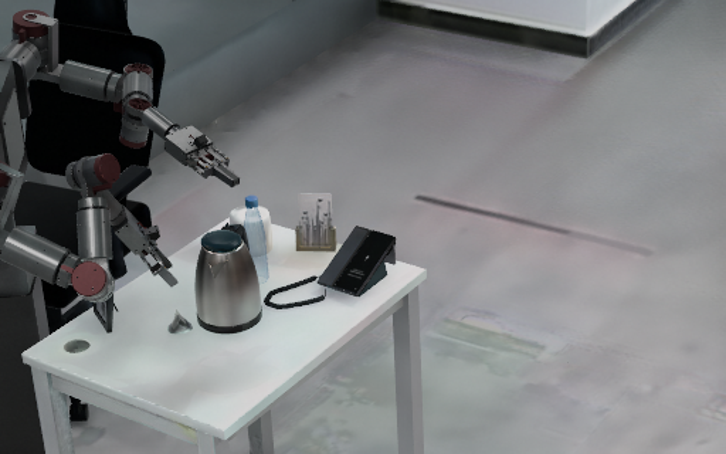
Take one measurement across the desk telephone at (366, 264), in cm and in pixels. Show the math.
Actual size ≈ 9.8 cm
Edges: (354, 256), (385, 277)
Size in pixels = √((385 - 354)² + (277 - 256)²) = 37 px
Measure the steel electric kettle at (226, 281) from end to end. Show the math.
Actual size ≈ 24.7 cm
Edges: (221, 228), (231, 333)
Size in pixels = √((231 - 221)² + (333 - 228)²) = 105 px
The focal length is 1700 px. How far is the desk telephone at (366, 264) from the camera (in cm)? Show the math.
Distance from the camera = focal length · actual size / size in pixels = 1700 · 9.8 / 37 = 450.3 cm
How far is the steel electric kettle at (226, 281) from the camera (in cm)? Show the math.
Distance from the camera = focal length · actual size / size in pixels = 1700 · 24.7 / 105 = 399.9 cm
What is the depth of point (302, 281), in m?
4.182
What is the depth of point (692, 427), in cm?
490.3
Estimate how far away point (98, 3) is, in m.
5.116
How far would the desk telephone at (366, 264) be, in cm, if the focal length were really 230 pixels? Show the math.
Distance from the camera = focal length · actual size / size in pixels = 230 · 9.8 / 37 = 60.9 cm
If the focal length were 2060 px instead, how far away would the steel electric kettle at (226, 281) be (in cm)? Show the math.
Distance from the camera = focal length · actual size / size in pixels = 2060 · 24.7 / 105 = 484.6 cm
